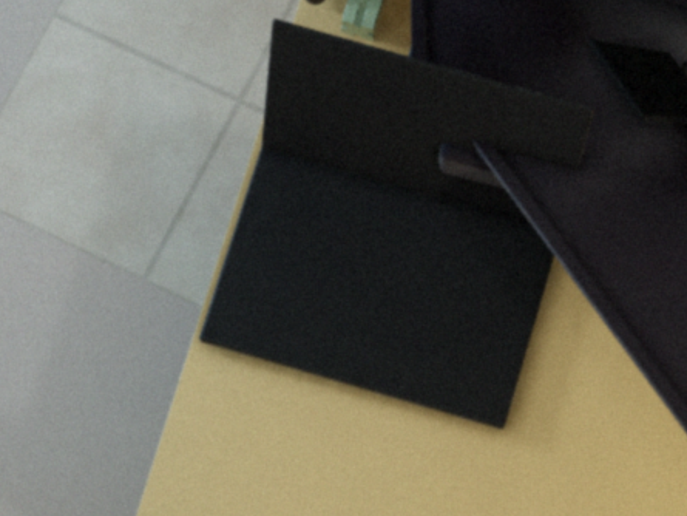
Measured from the camera, the laptop at (360,139) is three hundred sixteen centimetres away.
The estimated distance from the point at (127,332) to the laptop at (360,139) is eighty-eight centimetres.
The depth of the point at (178,309) exceeds that of the point at (451,283) by seventy-six centimetres.
The z-distance from the camera to the point at (613,385) is three hundred seventeen centimetres.
